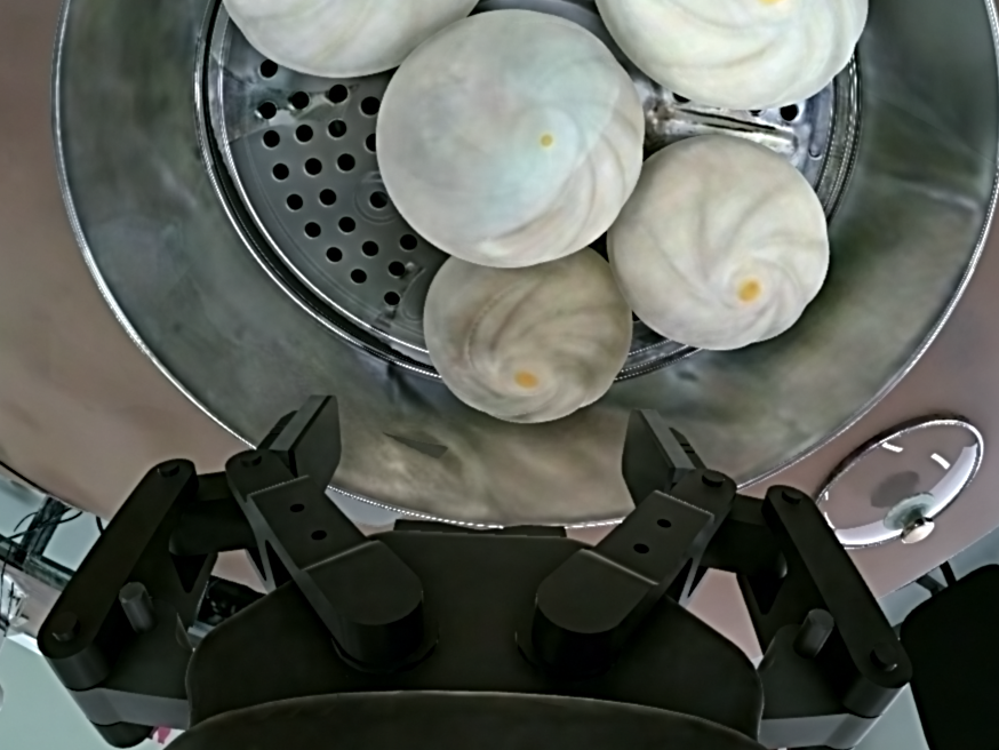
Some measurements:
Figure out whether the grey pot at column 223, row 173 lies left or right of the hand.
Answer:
left
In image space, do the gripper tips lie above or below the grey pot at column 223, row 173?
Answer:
below
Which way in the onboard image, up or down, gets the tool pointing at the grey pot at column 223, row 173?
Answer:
up
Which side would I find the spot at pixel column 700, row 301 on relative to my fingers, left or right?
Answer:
right
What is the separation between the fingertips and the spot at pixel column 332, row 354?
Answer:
3.5 inches
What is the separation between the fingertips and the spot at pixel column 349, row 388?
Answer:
2.9 inches
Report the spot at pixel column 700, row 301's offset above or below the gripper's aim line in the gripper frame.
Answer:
up by 1.4 inches
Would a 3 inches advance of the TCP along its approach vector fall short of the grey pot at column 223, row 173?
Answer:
no
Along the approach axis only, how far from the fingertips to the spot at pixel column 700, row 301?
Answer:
0.5 inches
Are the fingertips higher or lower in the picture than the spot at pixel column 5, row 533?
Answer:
higher
